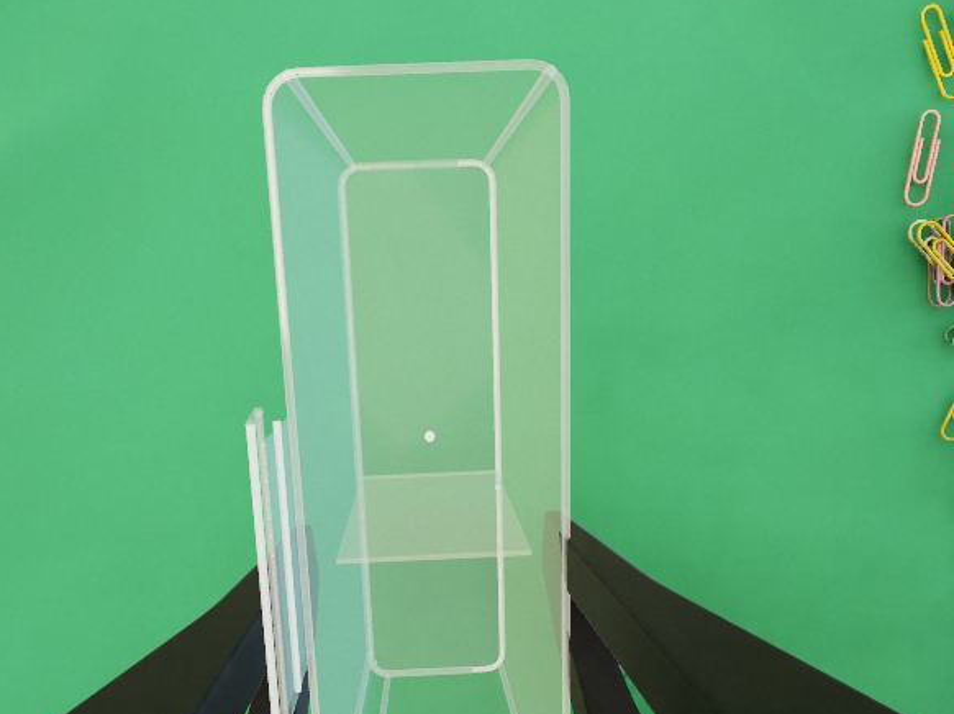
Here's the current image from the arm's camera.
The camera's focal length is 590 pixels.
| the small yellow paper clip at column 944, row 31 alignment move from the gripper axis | right 15.4 centimeters, then up 9.5 centimeters |
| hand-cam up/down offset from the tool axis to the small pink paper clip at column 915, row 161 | up 6.1 centimeters |
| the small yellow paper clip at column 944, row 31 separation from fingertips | 20.7 centimeters |
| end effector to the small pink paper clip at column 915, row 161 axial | 9.1 centimeters |
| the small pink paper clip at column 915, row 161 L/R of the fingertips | right |
